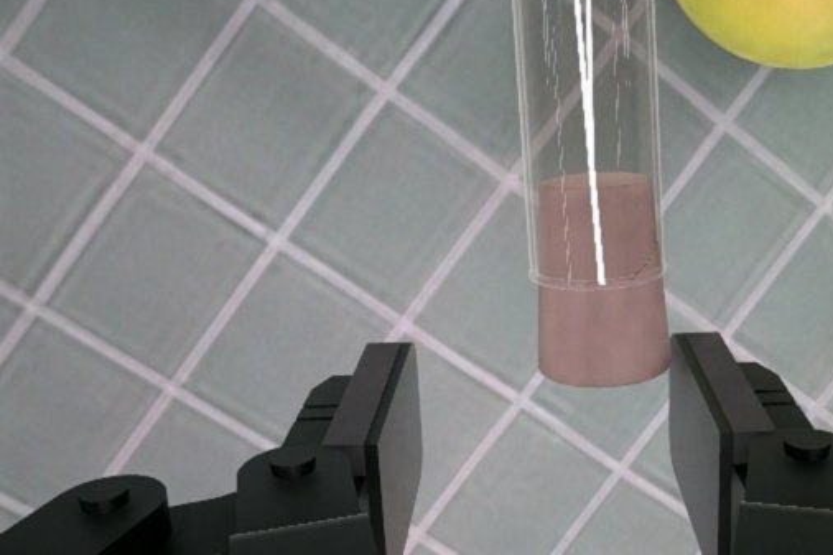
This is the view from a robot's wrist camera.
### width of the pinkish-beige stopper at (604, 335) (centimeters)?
1.8

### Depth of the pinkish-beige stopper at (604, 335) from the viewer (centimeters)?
13.8

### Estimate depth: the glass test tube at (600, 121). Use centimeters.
13.2

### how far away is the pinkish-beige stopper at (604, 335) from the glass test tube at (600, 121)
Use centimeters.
2.9

